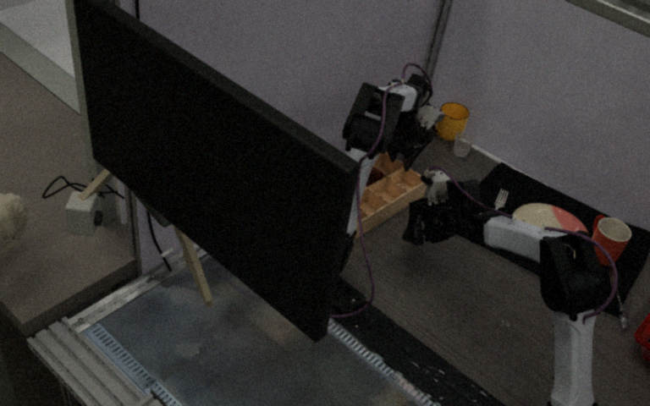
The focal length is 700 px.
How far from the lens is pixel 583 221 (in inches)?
75.34

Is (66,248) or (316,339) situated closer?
(316,339)

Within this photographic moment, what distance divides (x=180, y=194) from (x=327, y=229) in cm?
31.2

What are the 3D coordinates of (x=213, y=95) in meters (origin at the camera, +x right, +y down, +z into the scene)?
(-0.142, -0.137, 0.894)

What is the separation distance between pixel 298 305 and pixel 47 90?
1.425 m

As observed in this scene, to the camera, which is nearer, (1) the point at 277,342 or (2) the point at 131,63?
(2) the point at 131,63

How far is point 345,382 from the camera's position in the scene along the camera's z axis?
1.440 meters

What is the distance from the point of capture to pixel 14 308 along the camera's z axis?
1475 millimetres

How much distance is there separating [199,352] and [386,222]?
2.019ft

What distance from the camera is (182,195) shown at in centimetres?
106.8

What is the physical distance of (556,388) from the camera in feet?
4.168

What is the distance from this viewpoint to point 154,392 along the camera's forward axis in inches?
54.20

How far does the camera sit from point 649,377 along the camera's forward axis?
1.547 meters

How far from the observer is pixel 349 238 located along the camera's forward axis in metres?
1.520

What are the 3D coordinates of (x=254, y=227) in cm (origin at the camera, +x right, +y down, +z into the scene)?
(-9.7, 3.4, 96.8)

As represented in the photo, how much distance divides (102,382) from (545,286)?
2.821 ft
